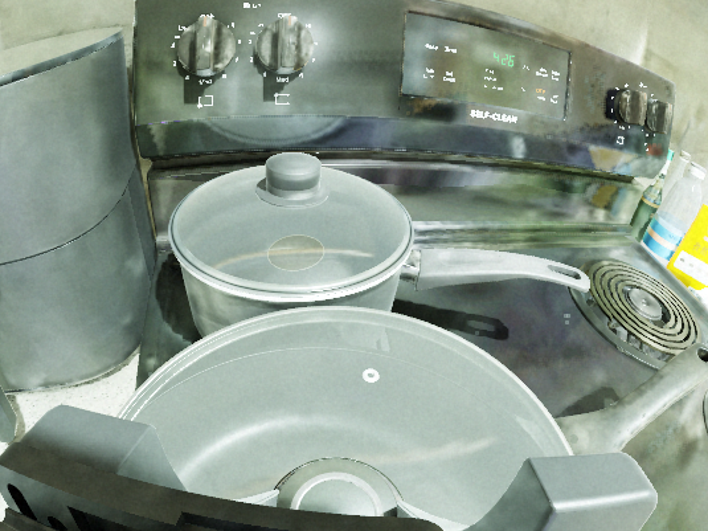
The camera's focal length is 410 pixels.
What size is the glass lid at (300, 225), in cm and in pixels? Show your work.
Physical size ≈ 19.1 cm
Opposite edges: (168, 225), (412, 225)
Apparent size = 412 - 168 = 244 px
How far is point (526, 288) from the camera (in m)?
0.47
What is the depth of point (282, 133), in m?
0.38
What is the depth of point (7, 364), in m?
0.28
